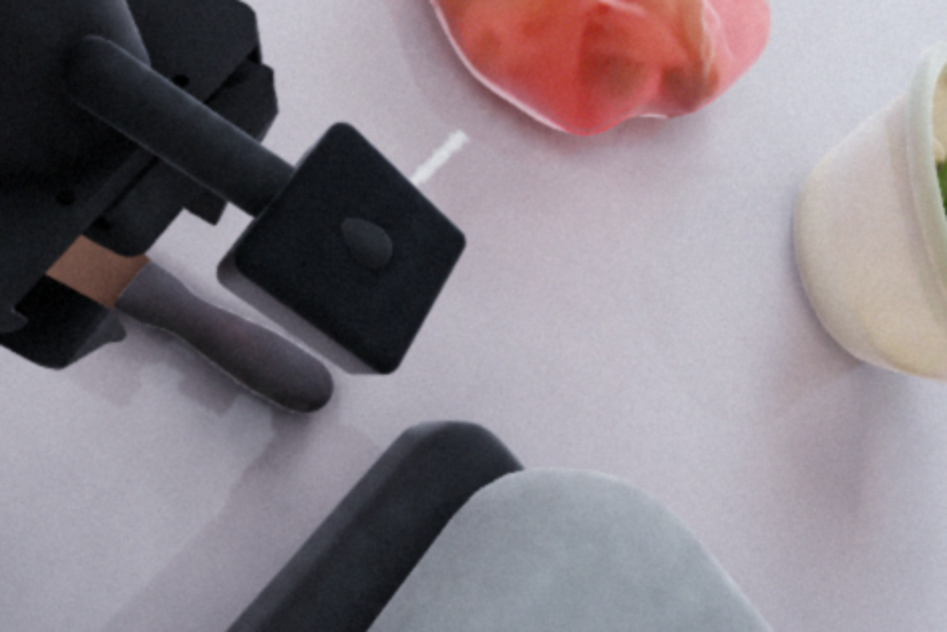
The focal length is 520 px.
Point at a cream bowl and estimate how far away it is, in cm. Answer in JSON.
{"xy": [879, 262], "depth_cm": 44.7}
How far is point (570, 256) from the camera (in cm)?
39.3
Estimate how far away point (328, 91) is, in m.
0.32
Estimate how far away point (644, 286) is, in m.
0.43
